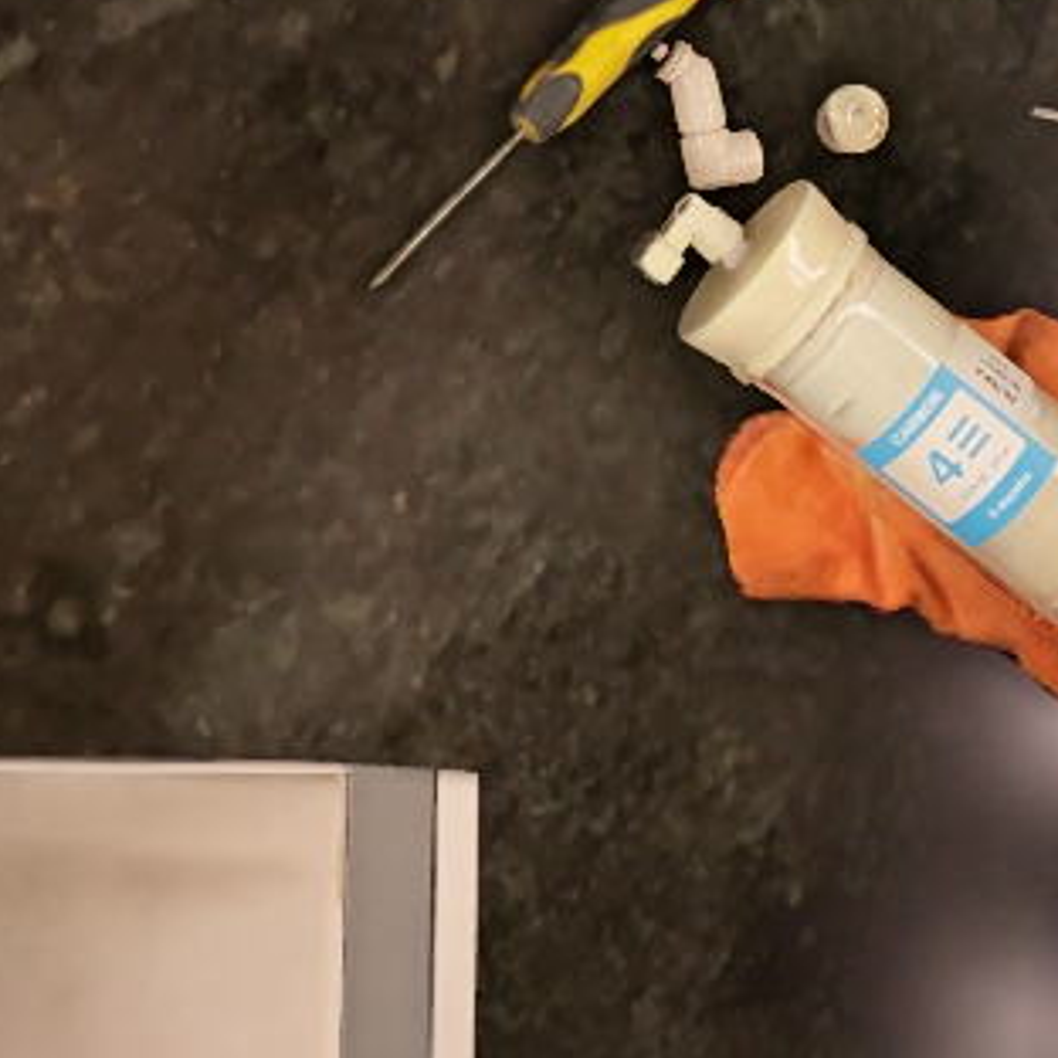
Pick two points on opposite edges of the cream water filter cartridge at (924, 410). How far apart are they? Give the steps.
True span ≈ 5.5 cm
Edges: (870, 474), (984, 342)
Span in pixels = √((984 − 870)² + (474 − 342)²) = 174 px
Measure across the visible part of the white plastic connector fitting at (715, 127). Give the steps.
True span ≈ 4.4 cm
Edges: (696, 54), (730, 185)
Span in pixels = √((730 − 696)² + (185 − 54)²) = 135 px
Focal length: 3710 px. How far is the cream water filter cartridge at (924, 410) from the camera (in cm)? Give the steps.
Distance from the camera = focal length × true span ÷ span in pixels = 3710 × 5.5 ÷ 174 = 117.3 cm
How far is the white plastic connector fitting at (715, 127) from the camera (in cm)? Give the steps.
Distance from the camera = focal length × true span ÷ span in pixels = 3710 × 4.4 ÷ 135 = 120.9 cm
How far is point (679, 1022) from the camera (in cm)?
117.5
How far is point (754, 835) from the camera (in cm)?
119.1
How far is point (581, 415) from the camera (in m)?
1.181
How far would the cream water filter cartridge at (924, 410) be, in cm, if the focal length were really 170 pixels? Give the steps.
Distance from the camera = focal length × true span ÷ span in pixels = 170 × 5.5 ÷ 174 = 5.4 cm
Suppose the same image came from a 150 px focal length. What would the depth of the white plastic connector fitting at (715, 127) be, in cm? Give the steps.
Distance from the camera = focal length × true span ÷ span in pixels = 150 × 4.4 ÷ 135 = 4.9 cm
